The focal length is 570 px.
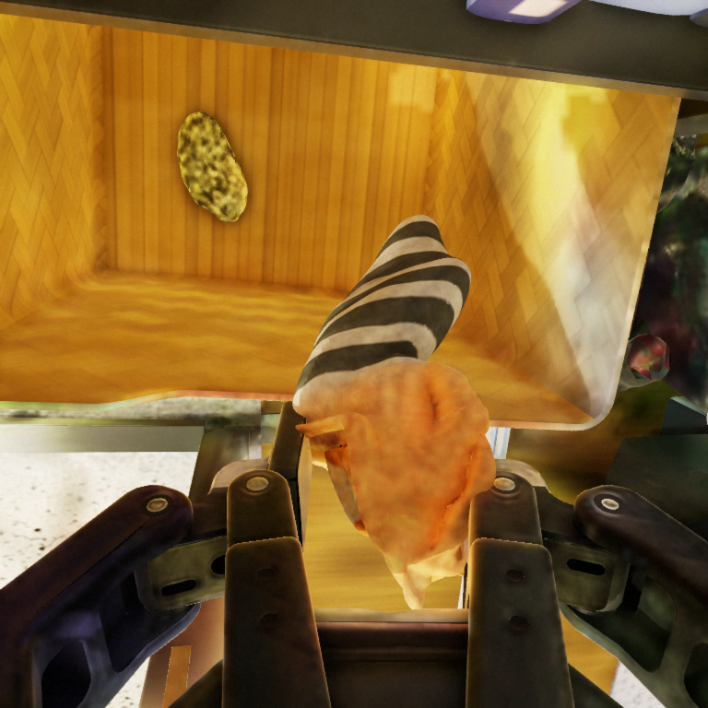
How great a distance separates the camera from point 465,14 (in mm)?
182

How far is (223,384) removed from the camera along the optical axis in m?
0.259

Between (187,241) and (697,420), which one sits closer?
(187,241)

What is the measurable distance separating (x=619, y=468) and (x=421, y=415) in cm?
154.0

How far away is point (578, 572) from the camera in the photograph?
0.350 feet

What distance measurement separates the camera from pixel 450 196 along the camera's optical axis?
48.8cm

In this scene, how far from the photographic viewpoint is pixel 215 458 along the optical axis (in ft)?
3.771

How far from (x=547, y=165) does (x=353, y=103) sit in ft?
0.801

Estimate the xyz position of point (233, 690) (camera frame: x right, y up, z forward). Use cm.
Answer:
(-1.4, -3.9, 6.6)

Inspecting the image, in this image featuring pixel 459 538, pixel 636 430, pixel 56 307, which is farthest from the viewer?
pixel 636 430

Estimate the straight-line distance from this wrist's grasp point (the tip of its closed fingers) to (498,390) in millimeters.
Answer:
159

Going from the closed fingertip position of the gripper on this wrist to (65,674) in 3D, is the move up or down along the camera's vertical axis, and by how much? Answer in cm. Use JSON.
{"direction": "down", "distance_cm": 3.2}

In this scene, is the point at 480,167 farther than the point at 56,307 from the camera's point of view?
Yes

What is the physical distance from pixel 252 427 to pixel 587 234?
115.0cm

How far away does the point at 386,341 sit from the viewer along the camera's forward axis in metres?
0.141

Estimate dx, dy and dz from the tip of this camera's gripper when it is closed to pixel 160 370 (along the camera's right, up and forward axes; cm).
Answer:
(-9.7, 1.3, 11.0)

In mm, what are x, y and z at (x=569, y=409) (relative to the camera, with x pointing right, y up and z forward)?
(106, -27, 279)

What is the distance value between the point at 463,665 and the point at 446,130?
1.618 feet

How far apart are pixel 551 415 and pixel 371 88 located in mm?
367

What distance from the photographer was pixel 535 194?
1.114 ft

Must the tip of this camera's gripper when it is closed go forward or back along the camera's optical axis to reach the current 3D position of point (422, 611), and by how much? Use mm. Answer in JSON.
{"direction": "back", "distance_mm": 72}

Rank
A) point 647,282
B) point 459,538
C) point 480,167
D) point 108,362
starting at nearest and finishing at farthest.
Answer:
1. point 459,538
2. point 108,362
3. point 480,167
4. point 647,282

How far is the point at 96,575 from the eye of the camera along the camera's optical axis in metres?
0.090

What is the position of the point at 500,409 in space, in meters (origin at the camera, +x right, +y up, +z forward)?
(0.069, -0.026, 0.270)

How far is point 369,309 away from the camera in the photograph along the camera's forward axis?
149 mm

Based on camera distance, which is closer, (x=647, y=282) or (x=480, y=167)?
(x=480, y=167)

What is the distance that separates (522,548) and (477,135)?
1.313 feet
